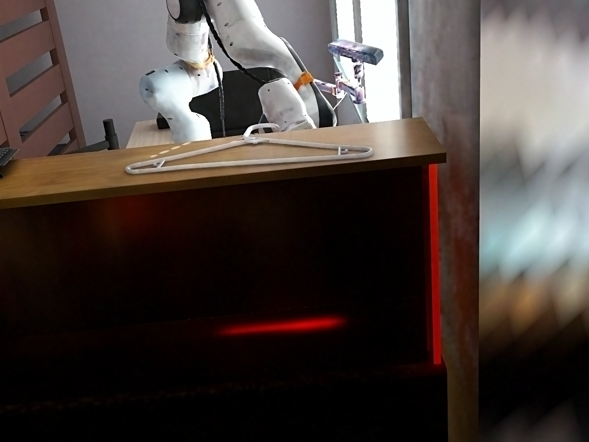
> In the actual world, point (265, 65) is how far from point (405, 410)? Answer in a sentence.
Going straight from point (265, 65) to point (405, 410) covers 0.84 meters.
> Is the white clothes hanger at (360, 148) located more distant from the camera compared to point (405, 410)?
No.
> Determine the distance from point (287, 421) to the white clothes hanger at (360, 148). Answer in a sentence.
The segment joining point (287, 421) and the white clothes hanger at (360, 148) has a length of 0.56 meters.
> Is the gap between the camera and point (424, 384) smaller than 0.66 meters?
No.
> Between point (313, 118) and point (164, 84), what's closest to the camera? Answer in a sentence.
For point (313, 118) versus point (164, 84), closer to the camera is point (313, 118).
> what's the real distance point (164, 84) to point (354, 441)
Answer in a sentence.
The distance separating point (164, 84) and point (354, 441) is roughly 1.08 meters.
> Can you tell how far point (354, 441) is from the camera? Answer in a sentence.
Point (354, 441) appears at a camera distance of 1.39 meters.
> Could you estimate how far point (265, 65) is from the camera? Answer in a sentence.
Relative to the camera, point (265, 65) sits at a depth of 1.67 meters.
